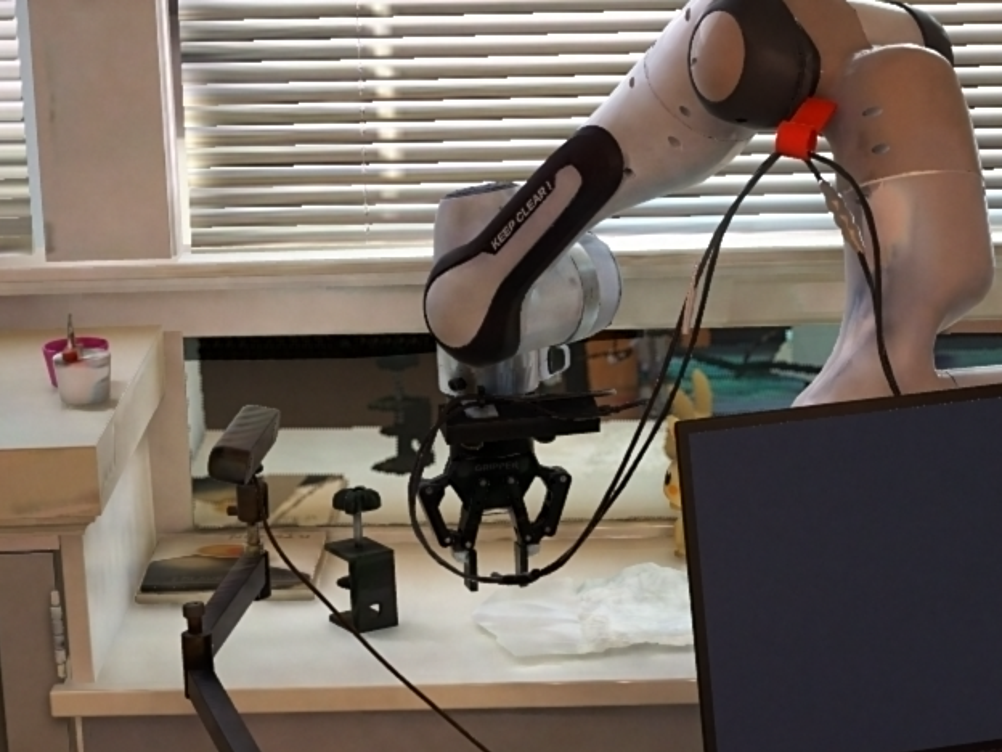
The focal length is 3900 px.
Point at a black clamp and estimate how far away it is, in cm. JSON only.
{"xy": [366, 580], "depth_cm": 347.1}
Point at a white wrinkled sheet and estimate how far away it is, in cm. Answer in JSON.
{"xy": [583, 627], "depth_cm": 346.5}
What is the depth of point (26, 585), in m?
3.343
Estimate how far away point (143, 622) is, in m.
3.535
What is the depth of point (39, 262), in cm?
368.2
